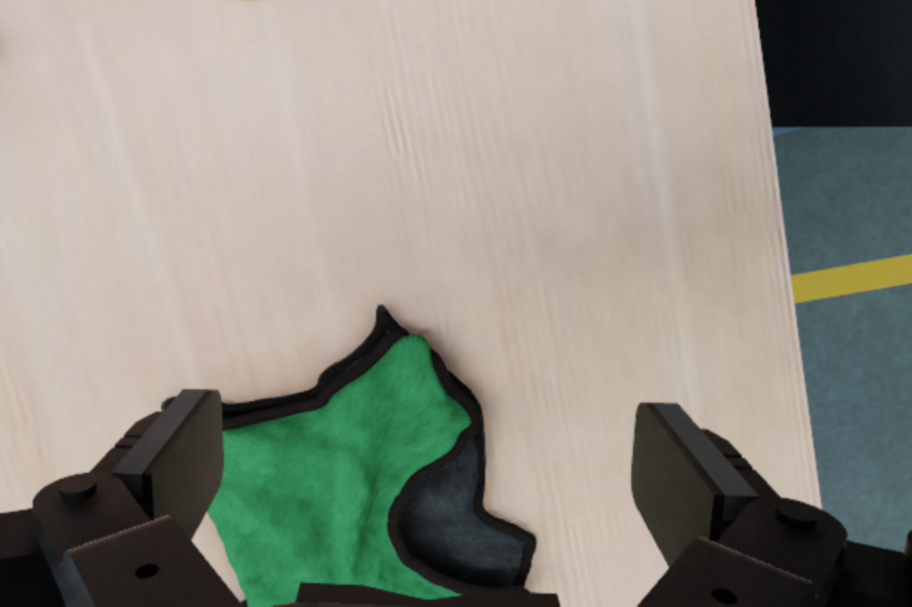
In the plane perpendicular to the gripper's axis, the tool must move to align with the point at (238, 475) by 0.104 m left and 0.135 m down.
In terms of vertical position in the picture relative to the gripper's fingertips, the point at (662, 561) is further down.
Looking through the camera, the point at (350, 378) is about 0.383 m away.
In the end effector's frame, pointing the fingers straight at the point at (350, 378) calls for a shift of 0.040 m left and 0.078 m down.
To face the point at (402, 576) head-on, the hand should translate 0.010 m left and 0.194 m down.
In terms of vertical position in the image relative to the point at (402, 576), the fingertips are further up.
